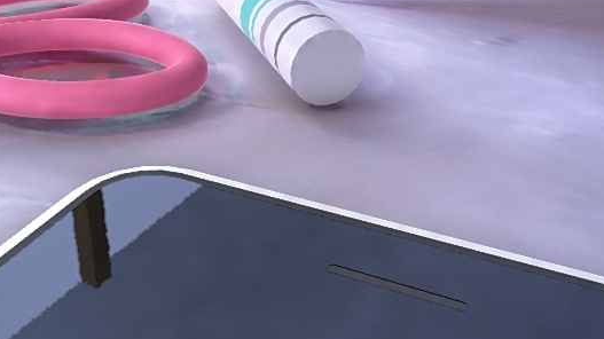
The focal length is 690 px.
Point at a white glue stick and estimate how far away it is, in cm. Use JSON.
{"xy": [276, 15], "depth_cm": 13.7}
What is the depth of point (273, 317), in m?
0.062
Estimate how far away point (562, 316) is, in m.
0.063
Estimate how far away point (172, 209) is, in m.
0.077
